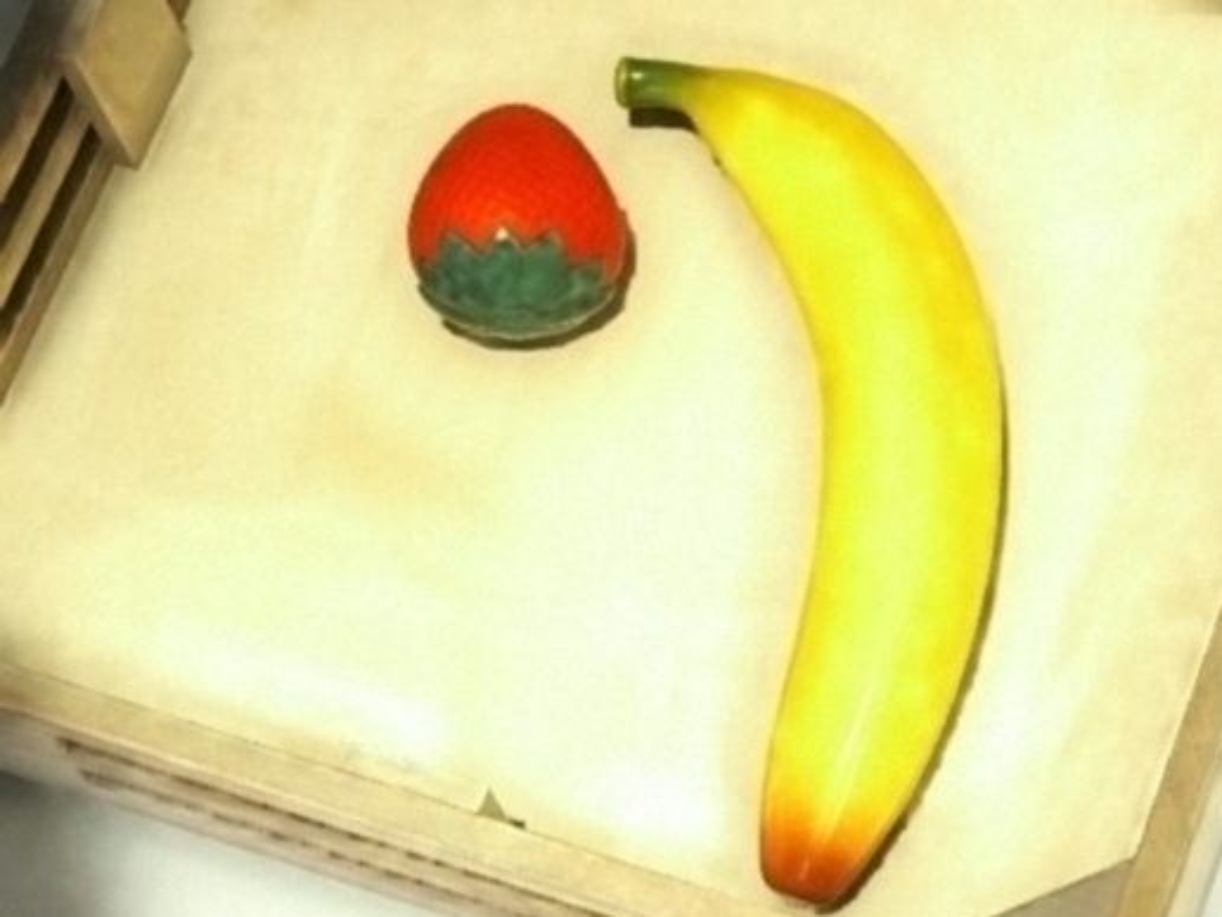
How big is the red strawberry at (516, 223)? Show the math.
Actual span ~ 4.8 cm
Endpoints: (516, 104), (516, 338)
Apparent span = 338 - 104 = 234 px
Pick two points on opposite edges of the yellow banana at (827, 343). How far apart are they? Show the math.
Actual span ~ 15.1 cm
Endpoints: (777, 76), (911, 791)
Apparent span = sqrt((911 - 777)**2 + (791 - 76)**2) = 727 px
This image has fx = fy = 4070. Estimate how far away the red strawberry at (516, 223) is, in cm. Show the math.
Distance from the camera = focal length * actual span / apparent span = 4070 * 4.8 / 234 = 83.5 cm
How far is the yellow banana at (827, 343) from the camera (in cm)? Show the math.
Distance from the camera = focal length * actual span / apparent span = 4070 * 15.1 / 727 = 84.5 cm
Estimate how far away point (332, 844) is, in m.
0.782
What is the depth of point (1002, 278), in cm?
83.6
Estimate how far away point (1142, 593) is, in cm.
80.6
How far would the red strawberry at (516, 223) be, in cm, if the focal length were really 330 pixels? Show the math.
Distance from the camera = focal length * actual span / apparent span = 330 * 4.8 / 234 = 6.8 cm
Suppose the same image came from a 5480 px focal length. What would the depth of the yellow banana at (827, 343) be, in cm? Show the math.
Distance from the camera = focal length * actual span / apparent span = 5480 * 15.1 / 727 = 113.8 cm
